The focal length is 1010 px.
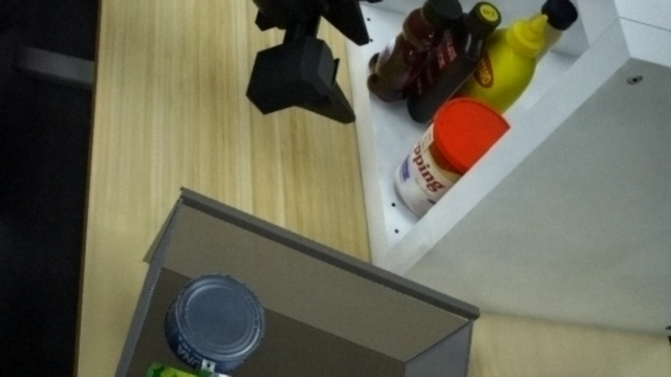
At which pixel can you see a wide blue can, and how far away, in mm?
(195, 333), 886 mm

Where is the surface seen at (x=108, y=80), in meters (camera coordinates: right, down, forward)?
(-0.233, -0.111, 1.035)

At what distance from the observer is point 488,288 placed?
103.3 centimetres

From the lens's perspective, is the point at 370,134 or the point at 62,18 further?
the point at 62,18

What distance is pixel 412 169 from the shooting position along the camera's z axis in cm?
103.2

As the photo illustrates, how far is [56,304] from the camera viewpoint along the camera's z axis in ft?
5.929

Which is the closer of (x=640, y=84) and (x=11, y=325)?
(x=640, y=84)

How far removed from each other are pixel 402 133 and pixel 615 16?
40.3 cm

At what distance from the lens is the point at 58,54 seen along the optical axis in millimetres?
2047

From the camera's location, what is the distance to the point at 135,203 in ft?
3.192

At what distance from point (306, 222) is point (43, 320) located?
0.901m

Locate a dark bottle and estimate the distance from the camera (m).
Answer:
[412, 42], 1.056 m

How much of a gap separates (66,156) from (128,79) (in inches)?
38.54

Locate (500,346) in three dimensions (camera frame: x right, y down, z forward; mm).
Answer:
(176, 168, 1073)

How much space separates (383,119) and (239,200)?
19.7 centimetres

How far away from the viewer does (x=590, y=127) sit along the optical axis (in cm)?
79.4

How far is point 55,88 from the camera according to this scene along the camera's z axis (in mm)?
2043

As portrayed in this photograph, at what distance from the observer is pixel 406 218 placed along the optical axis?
1.058 meters

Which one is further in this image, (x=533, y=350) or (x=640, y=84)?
(x=533, y=350)
